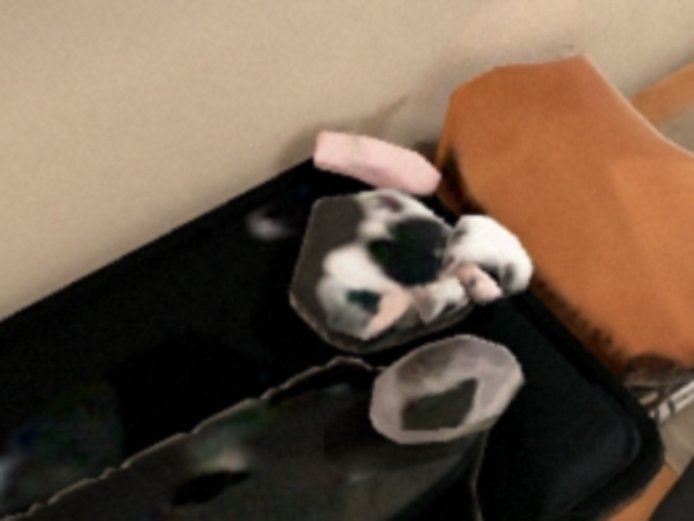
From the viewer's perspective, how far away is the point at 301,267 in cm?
65.5

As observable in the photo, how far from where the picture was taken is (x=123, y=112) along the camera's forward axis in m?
0.636

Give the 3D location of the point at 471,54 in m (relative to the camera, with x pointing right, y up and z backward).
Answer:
(0.079, 0.133, -0.809)

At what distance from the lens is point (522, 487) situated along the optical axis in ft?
2.095

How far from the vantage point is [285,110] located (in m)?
0.723

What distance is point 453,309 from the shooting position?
648mm

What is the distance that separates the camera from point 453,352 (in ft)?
1.791

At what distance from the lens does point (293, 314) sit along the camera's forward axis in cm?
69.0

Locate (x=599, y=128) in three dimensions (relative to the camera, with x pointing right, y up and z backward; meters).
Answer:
(0.156, 0.082, -0.790)

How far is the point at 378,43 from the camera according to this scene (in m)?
0.737

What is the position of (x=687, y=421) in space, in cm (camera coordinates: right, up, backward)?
(21.7, -10.3, -82.7)

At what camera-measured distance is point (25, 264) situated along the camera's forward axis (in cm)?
66.9
